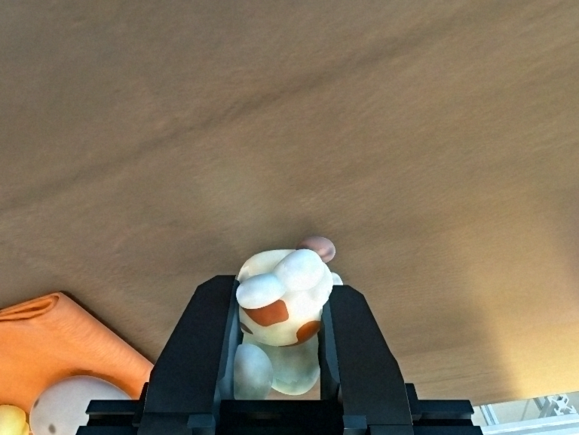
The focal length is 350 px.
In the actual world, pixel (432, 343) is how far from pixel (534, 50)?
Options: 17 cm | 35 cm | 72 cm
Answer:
17 cm
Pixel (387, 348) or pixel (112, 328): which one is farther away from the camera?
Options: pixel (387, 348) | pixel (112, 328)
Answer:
pixel (112, 328)
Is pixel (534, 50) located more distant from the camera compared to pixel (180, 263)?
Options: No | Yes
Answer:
No
